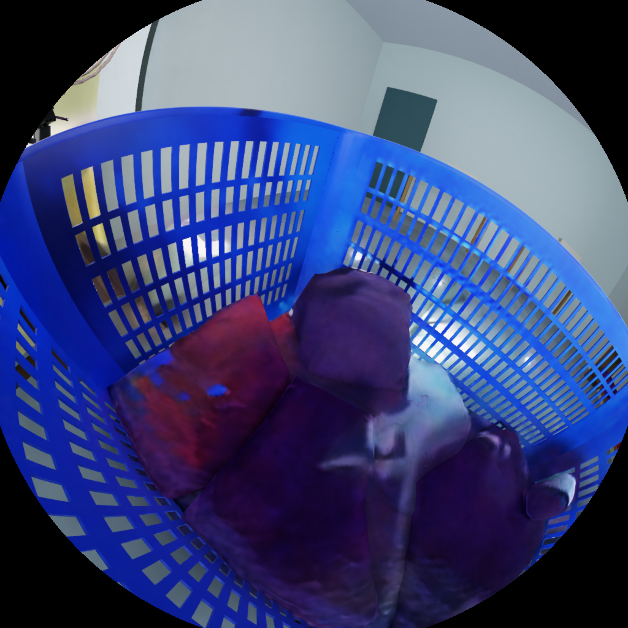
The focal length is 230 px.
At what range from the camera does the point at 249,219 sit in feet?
0.803

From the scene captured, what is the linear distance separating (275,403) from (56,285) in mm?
259

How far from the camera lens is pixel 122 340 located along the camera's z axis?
19.6 centimetres

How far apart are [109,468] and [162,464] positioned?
5.9cm

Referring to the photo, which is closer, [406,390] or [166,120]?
[166,120]

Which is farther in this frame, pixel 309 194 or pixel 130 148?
pixel 309 194

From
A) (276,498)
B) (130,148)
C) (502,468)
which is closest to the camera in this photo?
(130,148)

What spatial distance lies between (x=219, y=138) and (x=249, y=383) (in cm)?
23.7

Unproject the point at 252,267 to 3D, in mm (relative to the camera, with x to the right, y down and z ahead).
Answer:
(-85, -64, 306)

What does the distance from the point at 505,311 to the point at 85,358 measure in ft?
1.612

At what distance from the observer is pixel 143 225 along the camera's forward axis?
150mm

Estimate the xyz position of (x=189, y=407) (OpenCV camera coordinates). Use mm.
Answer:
(-123, 93, 192)

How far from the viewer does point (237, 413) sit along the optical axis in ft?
0.637

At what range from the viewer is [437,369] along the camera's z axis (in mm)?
323

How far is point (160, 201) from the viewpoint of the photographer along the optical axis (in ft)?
0.491

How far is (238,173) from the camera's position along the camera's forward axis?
19.1 centimetres

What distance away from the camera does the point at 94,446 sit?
89 millimetres

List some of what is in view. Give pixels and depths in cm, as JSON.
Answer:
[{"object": "blue plastic crate", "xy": [97, 357], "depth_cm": 16.9}]
